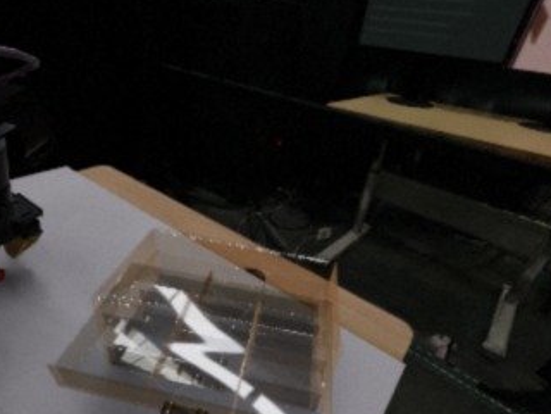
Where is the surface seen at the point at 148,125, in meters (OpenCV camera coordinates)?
(-0.649, -0.401, 1.655)

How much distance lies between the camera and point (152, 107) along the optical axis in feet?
5.376

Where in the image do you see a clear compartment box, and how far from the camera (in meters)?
(164, 332), 0.288 meters

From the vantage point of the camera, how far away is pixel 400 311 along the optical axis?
137.0cm

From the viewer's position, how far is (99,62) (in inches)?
64.77

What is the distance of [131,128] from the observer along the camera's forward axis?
6.644 ft

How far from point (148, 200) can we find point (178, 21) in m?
1.348

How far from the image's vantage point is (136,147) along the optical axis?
208.7 centimetres

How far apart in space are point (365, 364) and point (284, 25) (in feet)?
5.913

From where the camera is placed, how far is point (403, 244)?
185.7 cm

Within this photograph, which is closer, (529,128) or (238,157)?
(529,128)

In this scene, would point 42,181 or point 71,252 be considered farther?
point 42,181

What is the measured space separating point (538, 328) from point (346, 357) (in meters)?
1.433

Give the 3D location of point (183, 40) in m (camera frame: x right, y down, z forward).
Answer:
(-0.483, -0.832, 1.729)

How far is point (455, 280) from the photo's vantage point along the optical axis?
161.2cm

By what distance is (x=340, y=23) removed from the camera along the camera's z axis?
1711 millimetres

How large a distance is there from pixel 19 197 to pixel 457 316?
60.43 inches

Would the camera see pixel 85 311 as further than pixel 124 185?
No
